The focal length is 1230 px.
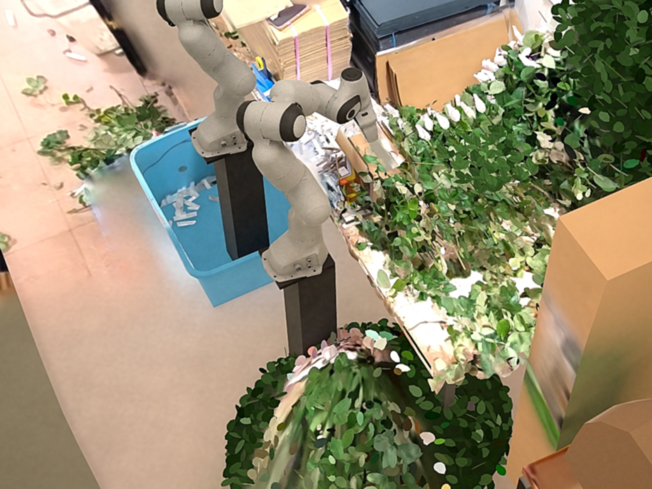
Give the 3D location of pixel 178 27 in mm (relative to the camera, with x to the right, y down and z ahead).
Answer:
(-474, -700, 3971)

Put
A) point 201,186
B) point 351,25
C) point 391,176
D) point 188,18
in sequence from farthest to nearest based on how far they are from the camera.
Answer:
point 201,186, point 351,25, point 391,176, point 188,18

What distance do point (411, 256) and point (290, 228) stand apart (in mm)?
408

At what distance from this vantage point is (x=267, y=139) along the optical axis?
11.909ft

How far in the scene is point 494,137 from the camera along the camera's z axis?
4287 millimetres

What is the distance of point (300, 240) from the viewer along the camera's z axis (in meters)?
4.014

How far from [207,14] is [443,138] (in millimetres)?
981

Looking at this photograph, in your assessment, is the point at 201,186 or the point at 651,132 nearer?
the point at 651,132

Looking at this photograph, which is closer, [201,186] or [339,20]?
[339,20]

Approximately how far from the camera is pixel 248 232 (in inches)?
191.09

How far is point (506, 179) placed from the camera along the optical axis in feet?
13.749

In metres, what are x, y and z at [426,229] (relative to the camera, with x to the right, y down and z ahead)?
(0.333, -0.049, 4.068)

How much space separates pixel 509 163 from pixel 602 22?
558mm

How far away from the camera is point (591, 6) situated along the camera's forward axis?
13.640 ft

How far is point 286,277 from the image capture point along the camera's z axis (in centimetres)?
409.2

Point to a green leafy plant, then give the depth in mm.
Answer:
(482,175), 4194 mm

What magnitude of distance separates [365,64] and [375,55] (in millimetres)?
112

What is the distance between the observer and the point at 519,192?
422.1cm
